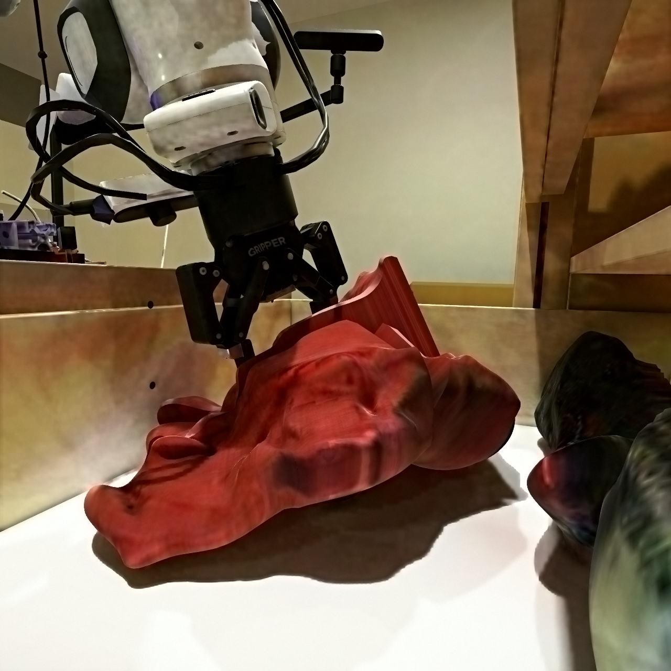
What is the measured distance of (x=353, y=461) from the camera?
0.241 m

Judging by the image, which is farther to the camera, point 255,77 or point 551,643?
point 255,77

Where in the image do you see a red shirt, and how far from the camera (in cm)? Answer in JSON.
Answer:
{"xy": [360, 425], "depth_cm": 25.3}

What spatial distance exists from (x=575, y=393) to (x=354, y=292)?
209mm

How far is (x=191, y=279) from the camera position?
30.8 centimetres

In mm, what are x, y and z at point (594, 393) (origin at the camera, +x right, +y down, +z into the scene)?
(201, 45, 346)

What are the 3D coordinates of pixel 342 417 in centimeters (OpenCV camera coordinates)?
(0.4, 4.8, 26.2)

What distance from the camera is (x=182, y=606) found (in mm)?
235

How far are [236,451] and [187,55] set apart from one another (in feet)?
0.836

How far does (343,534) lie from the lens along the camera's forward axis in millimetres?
304

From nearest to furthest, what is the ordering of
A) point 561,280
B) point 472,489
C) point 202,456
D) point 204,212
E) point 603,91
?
point 202,456 → point 204,212 → point 472,489 → point 603,91 → point 561,280

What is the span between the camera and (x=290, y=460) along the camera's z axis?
0.244 meters

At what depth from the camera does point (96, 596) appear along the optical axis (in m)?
0.240

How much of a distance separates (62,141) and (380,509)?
933mm

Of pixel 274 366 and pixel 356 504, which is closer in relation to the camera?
pixel 274 366

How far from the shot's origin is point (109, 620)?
22.4 centimetres

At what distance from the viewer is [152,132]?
253 mm

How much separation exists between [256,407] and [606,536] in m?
0.201
